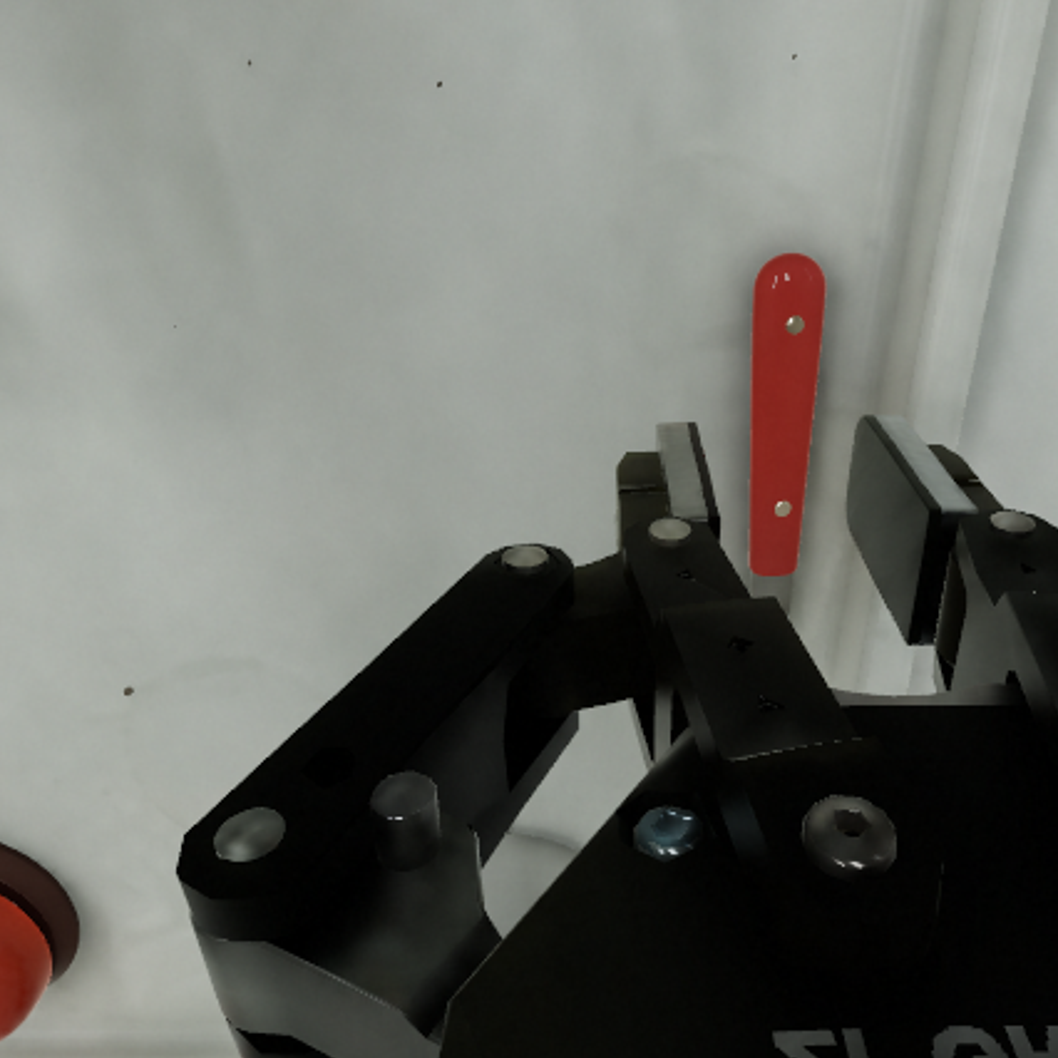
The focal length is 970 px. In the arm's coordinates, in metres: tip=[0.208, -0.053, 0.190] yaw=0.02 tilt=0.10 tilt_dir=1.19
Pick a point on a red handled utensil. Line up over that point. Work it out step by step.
Red handled utensil: at (773, 378)
Where the gripper would land: (692, 347)
Gap right in the image ~ 0.019 m
Gap up in the image ~ -0.006 m
Image right, in the arm's axes = (cos(yaw), sin(yaw)) = (cos(0.02), sin(0.02)) = (1.000, 0.020)
Image up, in the arm's axes = (-sin(yaw), cos(yaw)) = (-0.020, 1.000)
Move = gap right * image right + gap up * image up = 0.019 * (1.000, 0.020) + (-0.006) * (-0.020, 1.000) = (0.019, -0.006) m
New position = tip + move = (0.208, -0.053) + (0.019, -0.006) = (0.227, -0.059) m
Distance to move = sqrt(0.019**2 + (-0.006)**2) = 0.01992 m
Already lined up (within 0.02 m)? 0.01992 < 0.02, so yes
